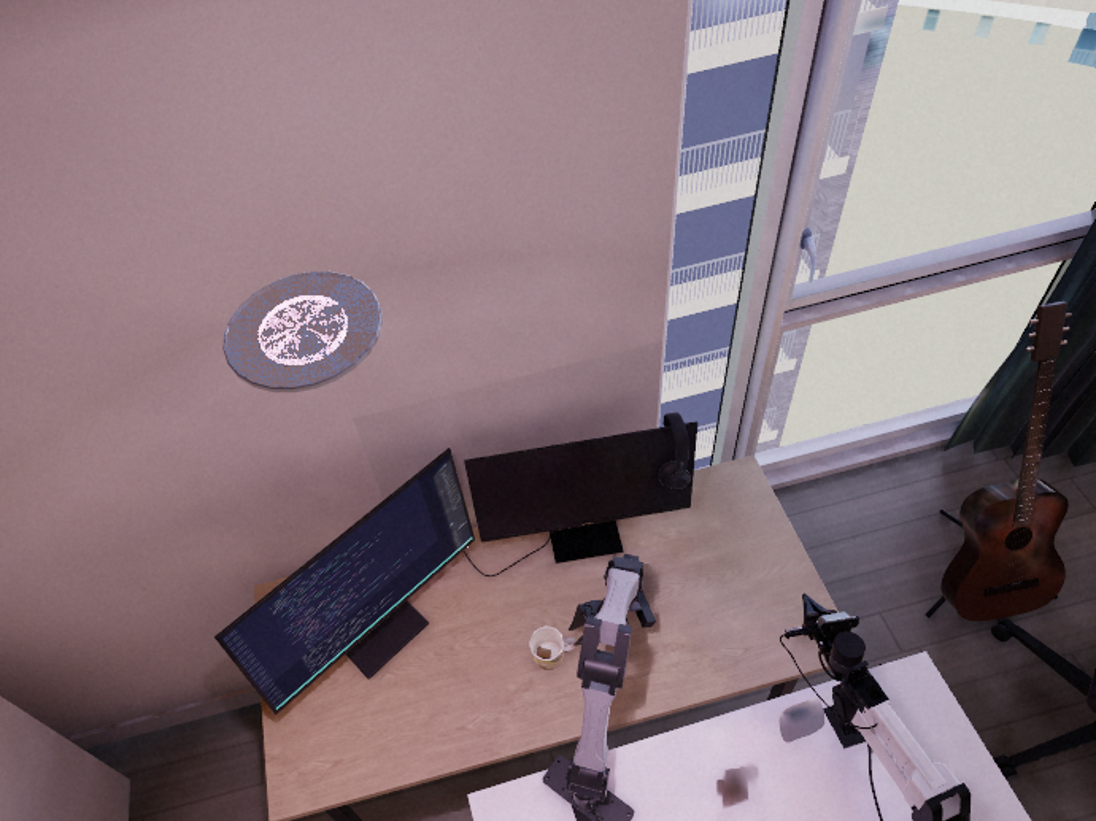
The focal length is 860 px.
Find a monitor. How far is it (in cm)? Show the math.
Location: (405, 539)
Endpoints: (254, 688), (468, 515)
Span in the image = sqrt((468 - 254)^2 + (688 - 515)^2) = 275 px
Real span: about 60.9 cm
Distance = focal length * real span / span in the image = 860 * 60.9 / 275 = 190.5 cm
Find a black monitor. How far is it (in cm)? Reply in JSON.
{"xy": [566, 480], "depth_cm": 203.2}
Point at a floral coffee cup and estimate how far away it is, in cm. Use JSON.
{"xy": [551, 635], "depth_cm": 206.5}
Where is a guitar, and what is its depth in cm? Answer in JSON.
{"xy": [1004, 550], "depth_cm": 258.6}
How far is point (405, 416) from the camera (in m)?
1.932
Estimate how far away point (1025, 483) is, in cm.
247.2
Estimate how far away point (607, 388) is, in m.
2.024
